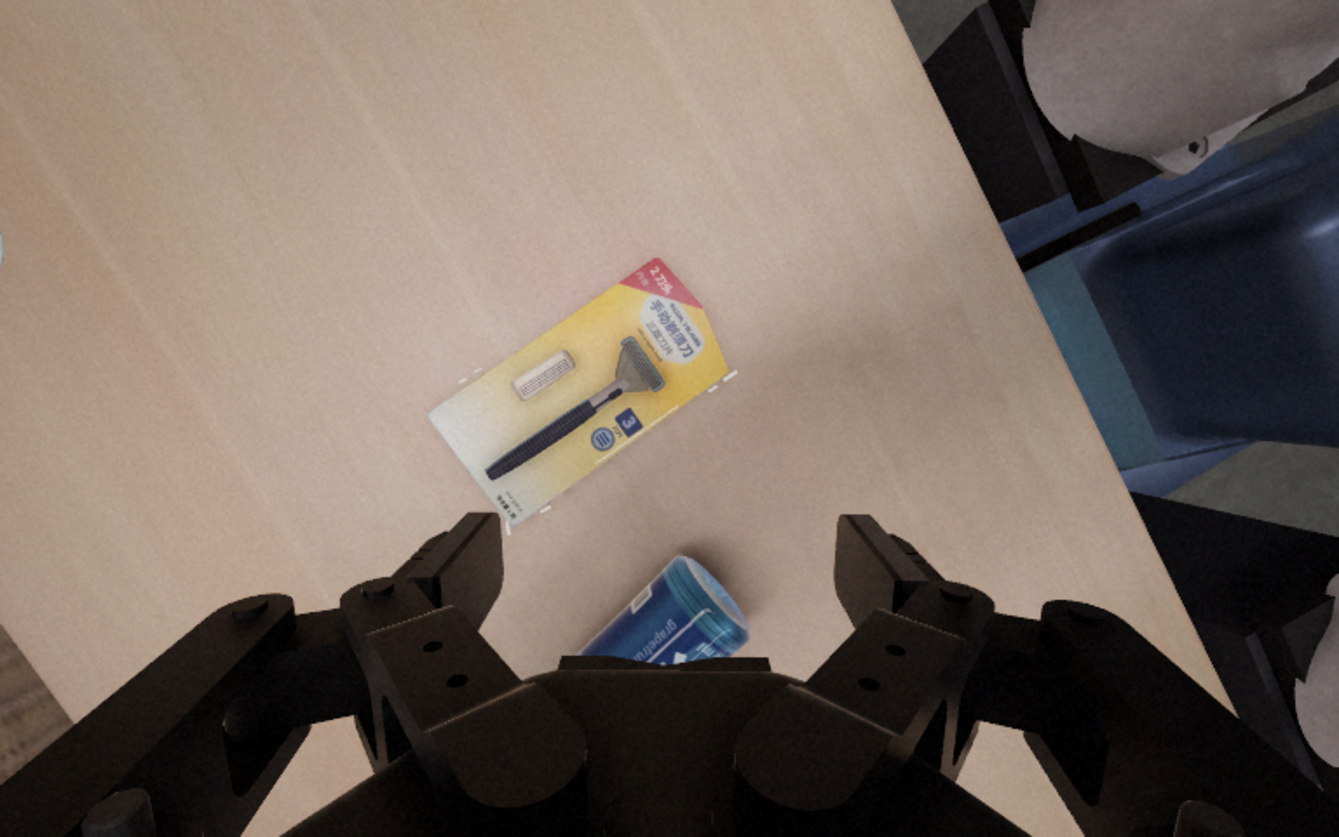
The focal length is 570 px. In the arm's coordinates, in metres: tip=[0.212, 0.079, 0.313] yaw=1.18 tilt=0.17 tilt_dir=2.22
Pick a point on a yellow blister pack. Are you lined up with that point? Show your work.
Yellow blister pack: at (647, 339)
Spot straight below the gripper: (642, 442)
Error right in the picture ≈ 0.003 m
Error up in the picture ≈ 0.068 m
Picture right, in the arm's axes = (cos(yaw), sin(yaw)) = (cos(1.18), sin(1.18)) = (0.381, 0.925)
Picture up, in the arm's axes = (-sin(yaw), cos(yaw)) = (-0.925, 0.381)
Move = error right × picture right + error up × picture up = 0.003 × (0.381, 0.925) + 0.068 × (-0.925, 0.381) = (-0.062, 0.029) m
Goal = tip + move = (0.212, 0.079) + (-0.062, 0.029) = (0.150, 0.108) m
Length of the move = √((-0.062)² + 0.029²) = 0.068 m
Lined up (within 0.02 m)? 0.068 ≥ 0.02, so no
